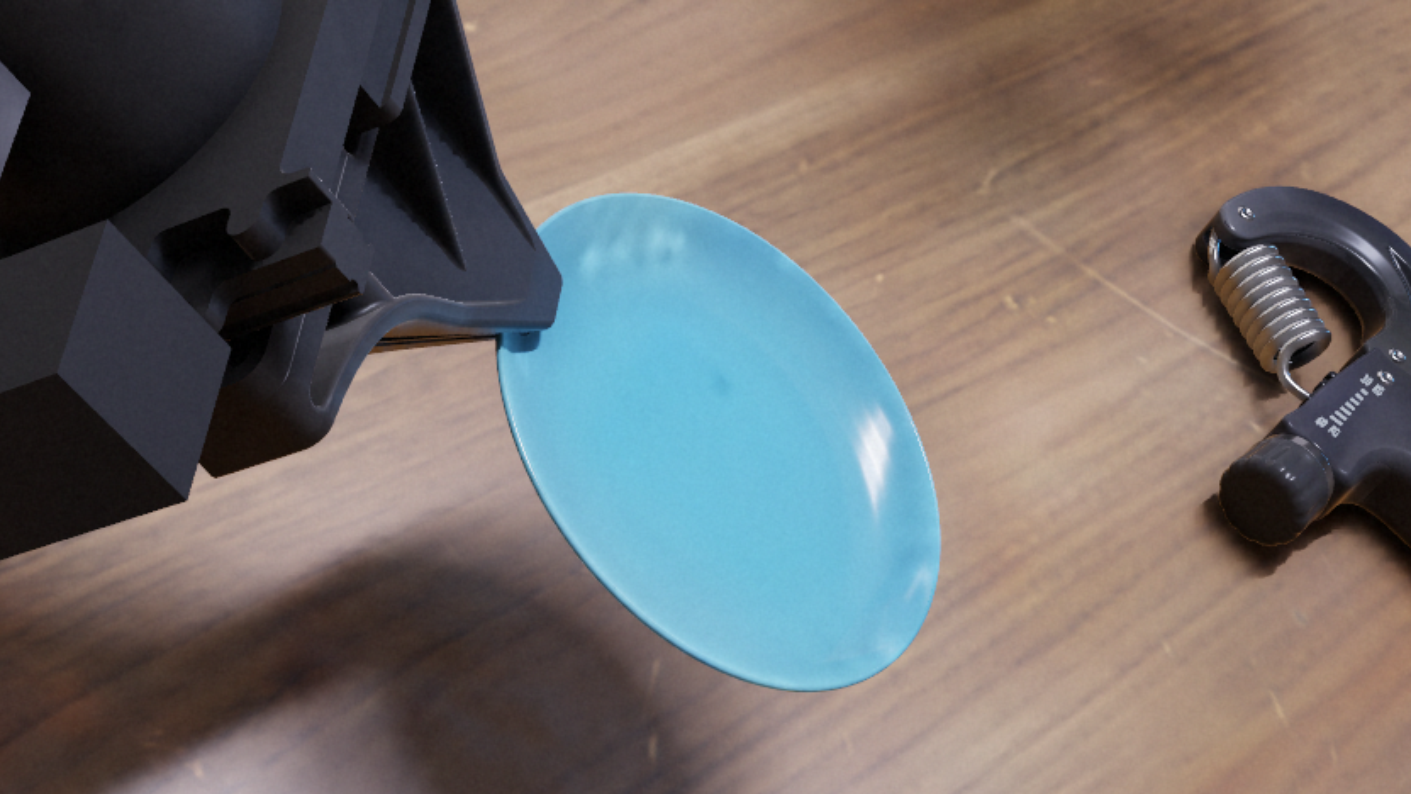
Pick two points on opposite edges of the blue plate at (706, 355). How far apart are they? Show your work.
Real size ≈ 9.9 cm
Edge pixels: (548, 217), (886, 668)
Size in pixels = sqrt((886 - 548)^2 + (668 - 217)^2) = 564 px
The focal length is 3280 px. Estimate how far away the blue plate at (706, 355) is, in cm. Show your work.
Depth = focal length * real size / size in pixels = 3280 * 9.9 / 564 = 57.6 cm
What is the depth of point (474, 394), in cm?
66.2
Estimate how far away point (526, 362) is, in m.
0.565
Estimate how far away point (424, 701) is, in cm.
61.6
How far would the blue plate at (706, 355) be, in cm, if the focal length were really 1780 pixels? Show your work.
Depth = focal length * real size / size in pixels = 1780 * 9.9 / 564 = 31.2 cm
